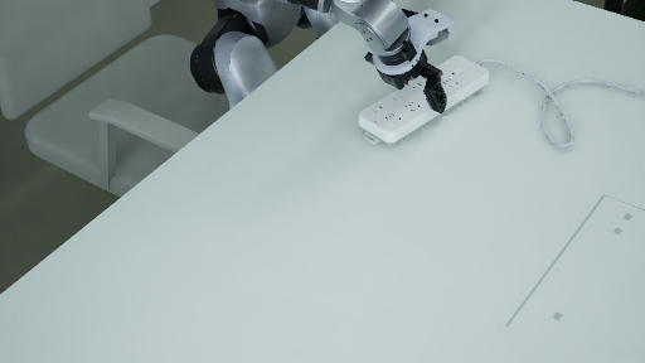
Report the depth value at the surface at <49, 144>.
196 cm

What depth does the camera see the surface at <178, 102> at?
204 cm

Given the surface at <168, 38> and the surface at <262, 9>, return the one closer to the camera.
The surface at <262, 9>

